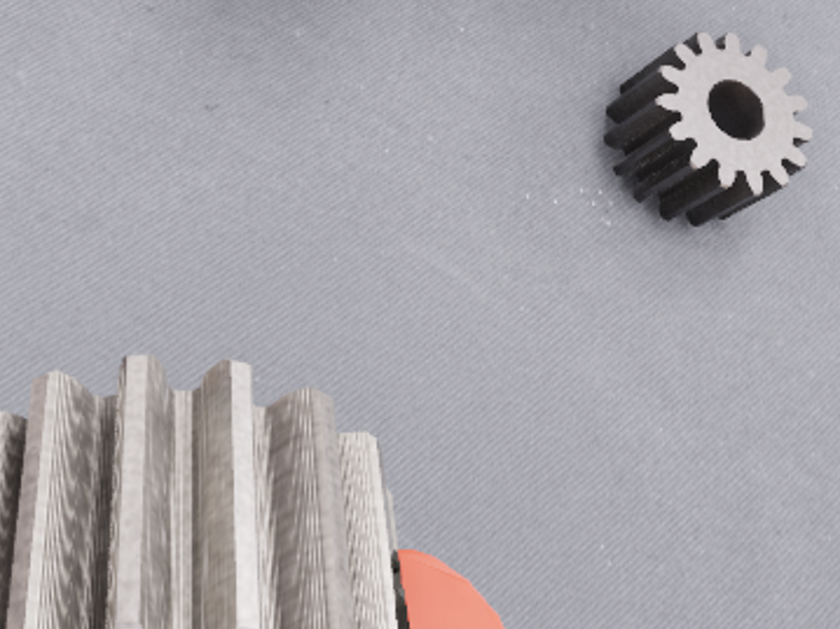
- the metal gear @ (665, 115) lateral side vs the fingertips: right
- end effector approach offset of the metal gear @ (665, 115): 18.8 cm
